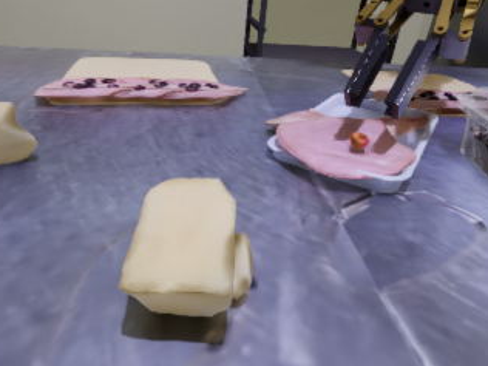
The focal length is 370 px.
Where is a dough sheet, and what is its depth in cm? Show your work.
Position in the image: (164, 71)
Opposite edges: (71, 68), (211, 71)
Size in pixels = √((211 − 71)² + (71 − 68)²) = 140 px
Physical size ≈ 22.0 cm
Distance from the camera = focal length × physical size / size in pixels = 370 × 22.0 / 140 = 58.1 cm
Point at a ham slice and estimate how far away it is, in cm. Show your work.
Position in the image: (388, 159)
Opposite edges: (284, 149), (410, 149)
Size in pixels = 410 − 284 = 126 px
Physical size ≈ 11.8 cm
Distance from the camera = focal length × physical size / size in pixels = 370 × 11.8 / 126 = 34.7 cm
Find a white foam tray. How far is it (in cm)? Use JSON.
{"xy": [393, 181], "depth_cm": 29.1}
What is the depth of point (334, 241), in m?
0.245
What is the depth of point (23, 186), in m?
0.281
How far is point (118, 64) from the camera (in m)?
0.613
